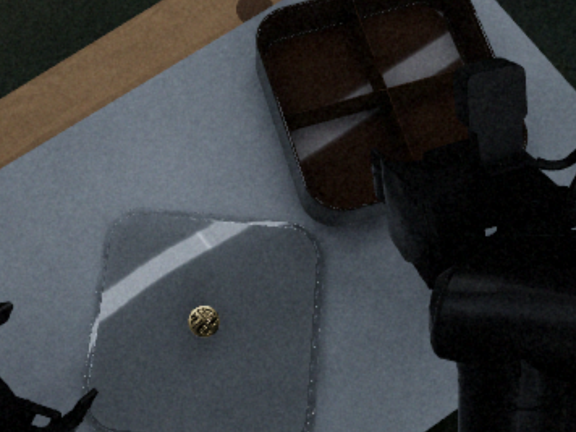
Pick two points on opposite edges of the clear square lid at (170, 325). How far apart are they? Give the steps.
Physical size ≈ 25.1 cm
Endpoints: (90, 317), (318, 342)
Size in pixels = √((318 − 90)² + (342 − 317)²) = 229 px
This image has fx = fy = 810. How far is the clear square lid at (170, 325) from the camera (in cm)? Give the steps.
Distance = focal length × physical size ÷ size in pixels = 810 × 25.1 ÷ 229 = 88.8 cm
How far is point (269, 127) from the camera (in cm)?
96.7
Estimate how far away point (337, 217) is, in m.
0.886
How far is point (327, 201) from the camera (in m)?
0.930
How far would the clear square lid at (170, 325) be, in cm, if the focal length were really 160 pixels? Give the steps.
Distance = focal length × physical size ÷ size in pixels = 160 × 25.1 ÷ 229 = 17.5 cm
